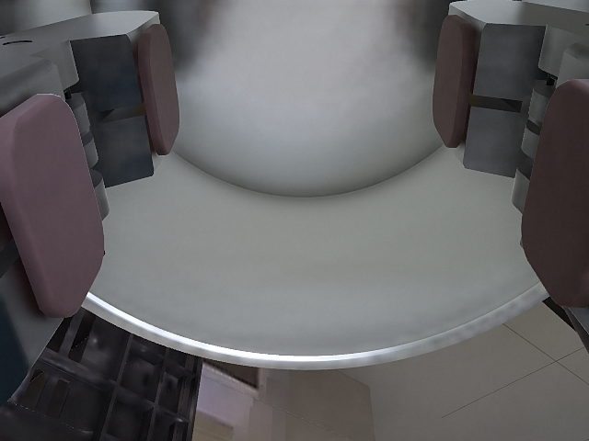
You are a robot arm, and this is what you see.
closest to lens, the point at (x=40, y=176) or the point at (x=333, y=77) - the point at (x=40, y=176)
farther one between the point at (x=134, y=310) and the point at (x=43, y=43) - the point at (x=134, y=310)
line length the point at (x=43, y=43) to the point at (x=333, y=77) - 0.101 metres
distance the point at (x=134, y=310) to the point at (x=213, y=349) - 0.025 metres
